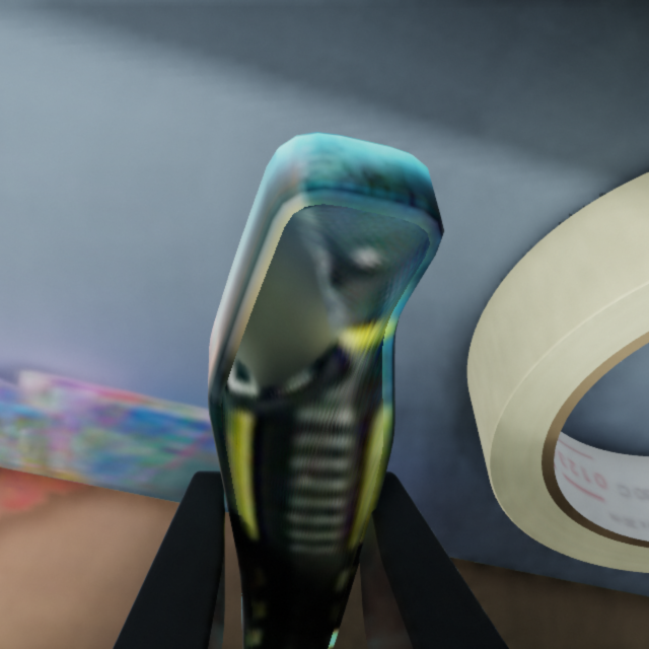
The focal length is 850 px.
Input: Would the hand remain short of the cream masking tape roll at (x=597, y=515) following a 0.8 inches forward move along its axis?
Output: yep
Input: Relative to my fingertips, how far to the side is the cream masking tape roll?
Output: 2.9 inches right, more or less.
